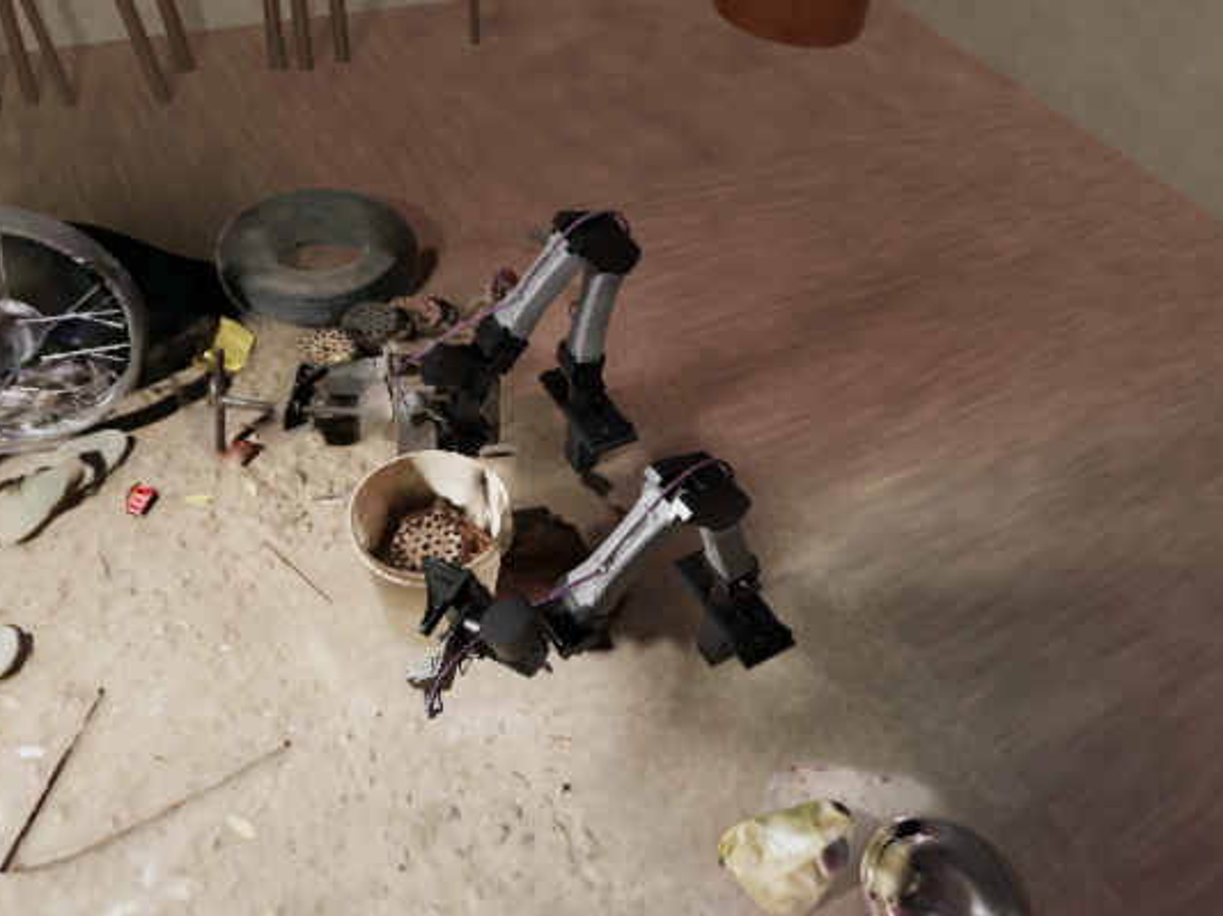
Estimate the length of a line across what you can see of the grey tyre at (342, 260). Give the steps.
True span ≈ 43.4 cm
Edge pixels: (216, 260), (419, 260)
Span in the image = 419 - 216 = 203 px
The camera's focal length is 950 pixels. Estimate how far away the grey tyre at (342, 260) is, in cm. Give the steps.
Distance = focal length × true span / span in the image = 950 × 43.4 / 203 = 203.1 cm
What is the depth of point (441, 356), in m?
1.54
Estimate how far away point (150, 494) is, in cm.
173.8
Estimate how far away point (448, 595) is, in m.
1.23
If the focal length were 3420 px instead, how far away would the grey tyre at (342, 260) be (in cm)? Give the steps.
Distance = focal length × true span / span in the image = 3420 × 43.4 / 203 = 731.2 cm
